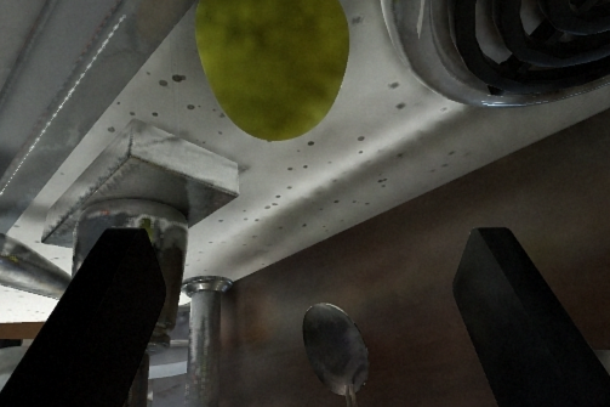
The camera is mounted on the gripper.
How far is the spoon at pixel (331, 356) in front of your fingers, counting only the gripper's forward direction?
Options: 5 cm | 3 cm | 1 cm

3 cm

What lateral correction lines the TCP up with point (363, 287)?
Options: 4 cm left | 4 cm right

4 cm right

Tell me whether the yellow lemon at pixel (246, 34) is left or right of the end effector.
Options: right | left

left

What is the projected distance from the fingertips to the tap lever at pixel (10, 271) along the approach direction?
Options: 8 cm | 4 cm

4 cm

Sideways, where's the tap lever at pixel (10, 271) compared to the fingertips?
Options: 13 cm right | 13 cm left

13 cm left

Advance the TCP 7 cm along its approach direction: would it remain short of point (209, 315)?
Options: Yes | No

Yes

Along the approach axis only, how far from the fingertips to point (363, 287)?
Options: 9 cm | 3 cm | 5 cm

9 cm

